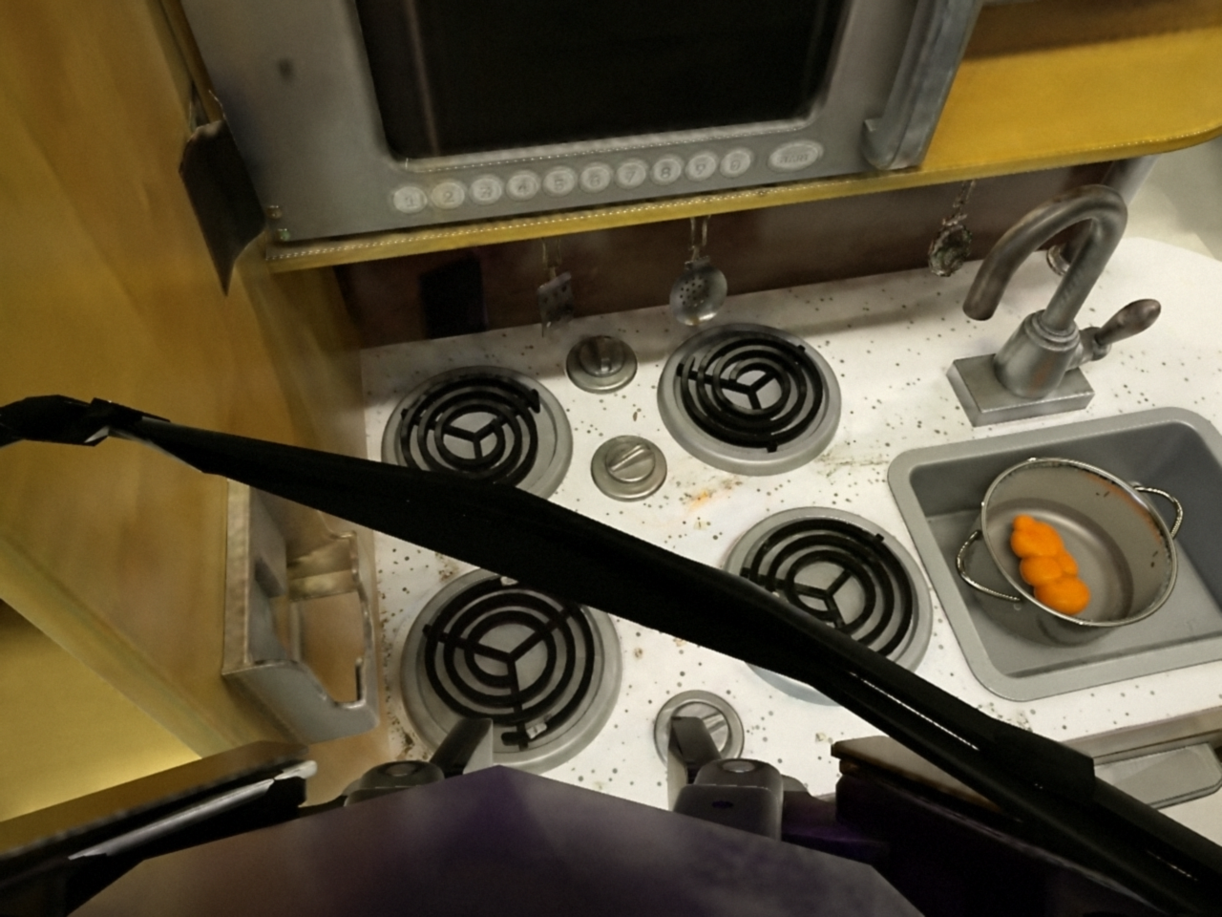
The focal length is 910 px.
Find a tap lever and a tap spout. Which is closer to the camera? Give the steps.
Tap lever: pixel (1137, 310), depth ≈ 60.0 cm
Tap spout: pixel (1035, 233), depth ≈ 51.6 cm
Comparison: 51.6 < 60.0
Closer to the camera: tap spout
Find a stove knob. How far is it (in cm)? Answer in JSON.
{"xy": [595, 360], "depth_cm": 67.8}
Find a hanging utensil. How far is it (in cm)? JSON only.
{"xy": [945, 245], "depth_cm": 66.0}
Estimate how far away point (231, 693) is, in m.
0.267
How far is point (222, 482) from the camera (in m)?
0.292
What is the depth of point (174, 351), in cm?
26.6
